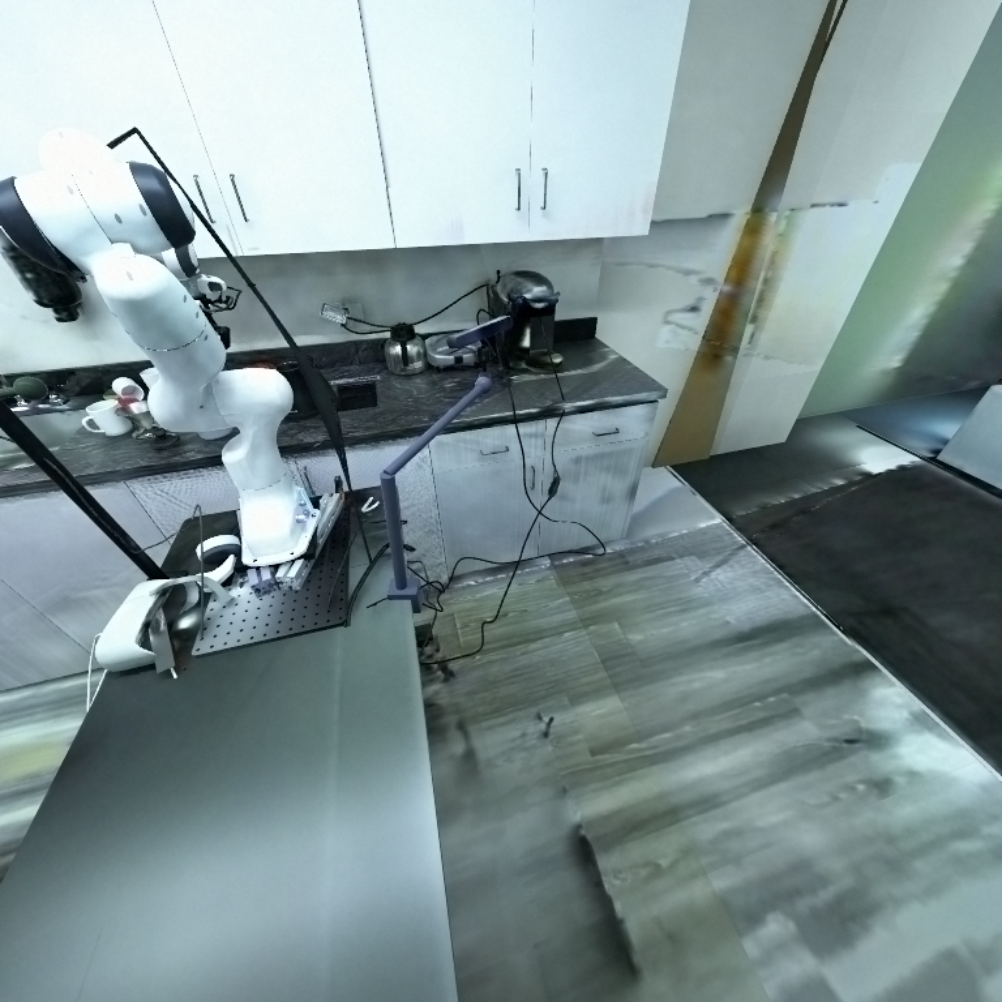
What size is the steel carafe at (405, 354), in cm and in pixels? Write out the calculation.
Real span ≈ 16.7 cm
Endpoints: (404, 330), (407, 375)
Apparent span = √((407 − 404)² + (375 − 330)²) = 45 px
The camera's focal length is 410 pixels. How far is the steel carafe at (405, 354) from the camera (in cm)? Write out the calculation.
Depth = focal length × real span / apparent span = 410 × 16.7 / 45 = 152.2 cm
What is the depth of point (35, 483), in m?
1.121
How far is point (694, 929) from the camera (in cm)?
103.7
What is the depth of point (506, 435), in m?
1.444
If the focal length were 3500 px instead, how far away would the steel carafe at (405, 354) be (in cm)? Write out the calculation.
Depth = focal length × real span / apparent span = 3500 × 16.7 / 45 = 1298.9 cm
